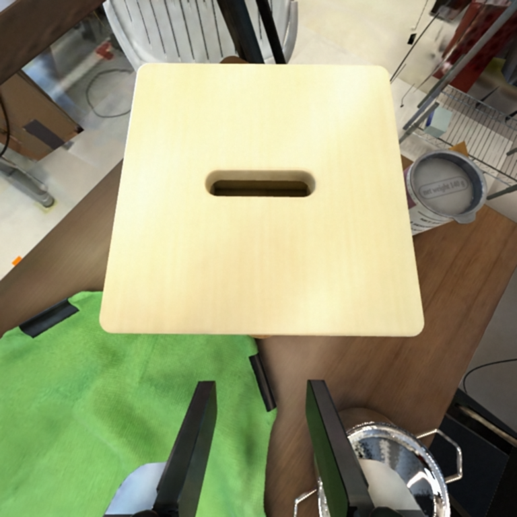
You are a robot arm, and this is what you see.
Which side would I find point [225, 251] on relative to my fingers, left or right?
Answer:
Left
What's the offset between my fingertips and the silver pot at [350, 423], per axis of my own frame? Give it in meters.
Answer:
Right 0.078 m; down 0.087 m; forward 0.050 m
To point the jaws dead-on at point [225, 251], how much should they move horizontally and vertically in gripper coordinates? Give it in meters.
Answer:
Left 0.017 m; up 0.068 m
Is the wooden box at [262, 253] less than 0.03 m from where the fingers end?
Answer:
No
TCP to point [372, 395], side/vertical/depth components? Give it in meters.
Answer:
Right 0.111 m; down 0.084 m; forward 0.072 m
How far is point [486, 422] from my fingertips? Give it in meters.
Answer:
Around 0.245 m
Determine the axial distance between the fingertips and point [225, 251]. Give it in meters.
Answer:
Around 0.012 m
